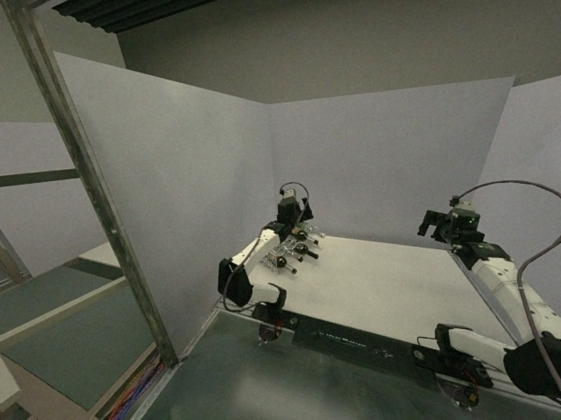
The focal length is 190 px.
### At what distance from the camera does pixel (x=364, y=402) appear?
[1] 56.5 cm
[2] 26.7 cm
[1] 56.5 cm

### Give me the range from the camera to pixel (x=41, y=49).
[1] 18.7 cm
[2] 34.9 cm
[2] 34.9 cm

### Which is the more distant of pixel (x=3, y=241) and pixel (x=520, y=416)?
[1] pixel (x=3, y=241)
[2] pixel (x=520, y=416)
[1] pixel (x=3, y=241)

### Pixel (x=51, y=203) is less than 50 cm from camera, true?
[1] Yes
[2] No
[2] No

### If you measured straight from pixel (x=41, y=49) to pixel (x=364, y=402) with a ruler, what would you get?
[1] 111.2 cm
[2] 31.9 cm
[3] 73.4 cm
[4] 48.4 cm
[1] 111.2 cm

